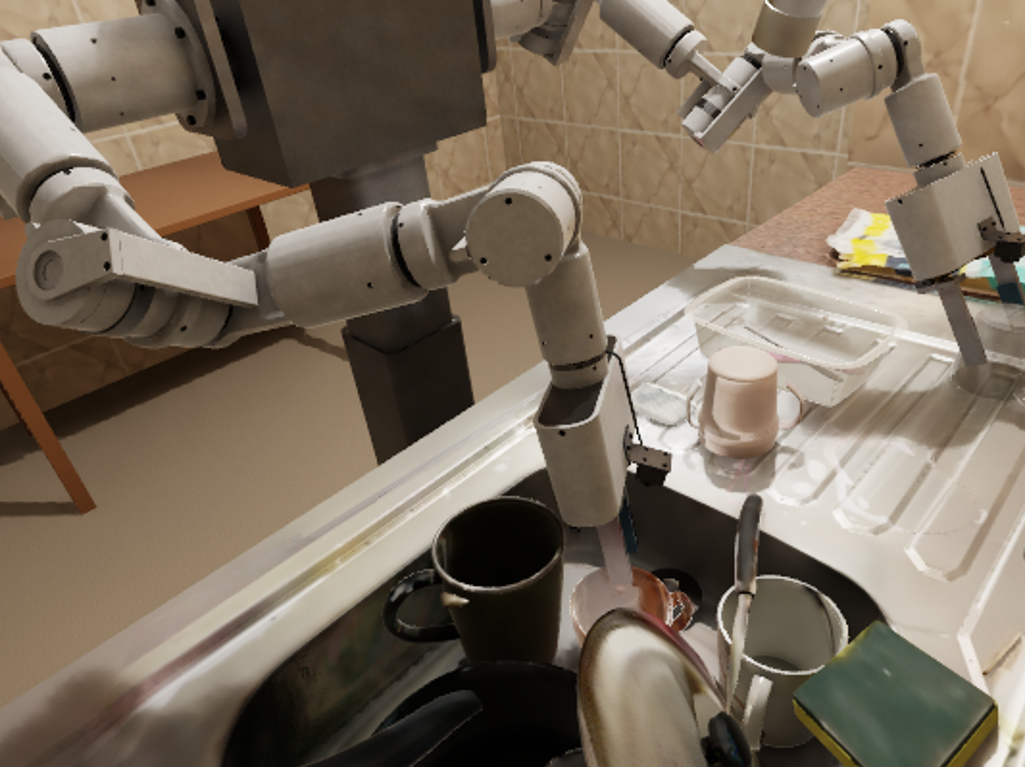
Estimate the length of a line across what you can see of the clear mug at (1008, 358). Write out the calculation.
True size ≈ 10.2 cm
Endpoints: (999, 401), (1020, 306)
Size in pixels = sqrt((1020 - 999)^2 + (401 - 306)^2) = 97 px
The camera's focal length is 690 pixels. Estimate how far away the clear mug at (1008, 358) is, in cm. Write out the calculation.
Depth = focal length * true size / size in pixels = 690 * 10.2 / 97 = 72.6 cm
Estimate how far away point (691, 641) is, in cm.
64.7
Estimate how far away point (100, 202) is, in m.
0.50
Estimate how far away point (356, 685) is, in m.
0.62
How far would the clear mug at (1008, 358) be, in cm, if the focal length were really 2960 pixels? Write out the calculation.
Depth = focal length * true size / size in pixels = 2960 * 10.2 / 97 = 311.3 cm
